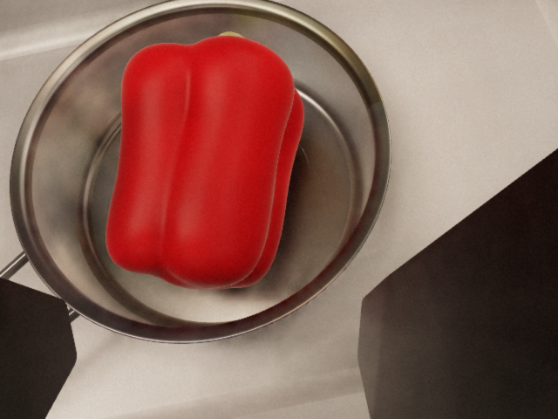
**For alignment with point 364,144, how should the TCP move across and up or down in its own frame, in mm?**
34 mm to the right, 10 mm up

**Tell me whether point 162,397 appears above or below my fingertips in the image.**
below

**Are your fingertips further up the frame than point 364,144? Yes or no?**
no

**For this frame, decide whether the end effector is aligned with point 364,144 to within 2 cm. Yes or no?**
no

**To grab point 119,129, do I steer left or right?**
left

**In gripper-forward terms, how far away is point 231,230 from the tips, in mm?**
about 31 mm

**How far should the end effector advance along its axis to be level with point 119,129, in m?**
about 0.094 m

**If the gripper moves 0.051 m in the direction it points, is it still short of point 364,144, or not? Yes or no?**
yes

